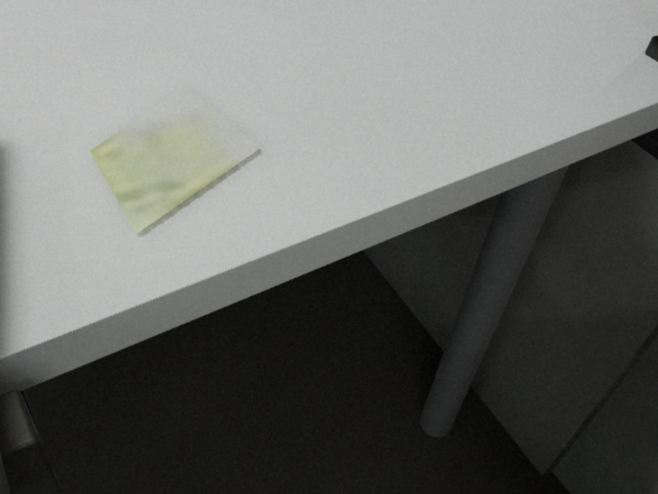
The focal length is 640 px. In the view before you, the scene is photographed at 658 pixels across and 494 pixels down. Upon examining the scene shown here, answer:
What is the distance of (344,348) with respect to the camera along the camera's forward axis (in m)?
1.059

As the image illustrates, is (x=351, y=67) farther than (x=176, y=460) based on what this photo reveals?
No

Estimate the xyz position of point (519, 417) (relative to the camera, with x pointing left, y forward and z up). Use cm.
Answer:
(-27.6, 93.7, -24.6)

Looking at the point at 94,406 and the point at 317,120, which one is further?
the point at 94,406

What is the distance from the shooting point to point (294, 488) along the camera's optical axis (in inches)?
35.38

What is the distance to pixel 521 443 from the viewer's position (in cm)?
95.4

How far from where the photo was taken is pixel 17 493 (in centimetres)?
26.2

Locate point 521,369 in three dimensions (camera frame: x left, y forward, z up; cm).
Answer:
(-26.6, 89.1, -16.8)

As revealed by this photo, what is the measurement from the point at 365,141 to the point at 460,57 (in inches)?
4.79

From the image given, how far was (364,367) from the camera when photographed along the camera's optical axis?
103.7cm

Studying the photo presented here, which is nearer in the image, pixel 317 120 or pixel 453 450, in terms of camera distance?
pixel 317 120

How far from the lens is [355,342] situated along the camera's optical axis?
1.070 m

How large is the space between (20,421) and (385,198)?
0.665 feet

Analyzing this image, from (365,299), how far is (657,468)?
51.9 cm

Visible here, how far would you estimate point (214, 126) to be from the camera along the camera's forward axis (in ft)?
1.237

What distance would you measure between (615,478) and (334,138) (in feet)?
2.221

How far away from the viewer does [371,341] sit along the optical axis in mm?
1073
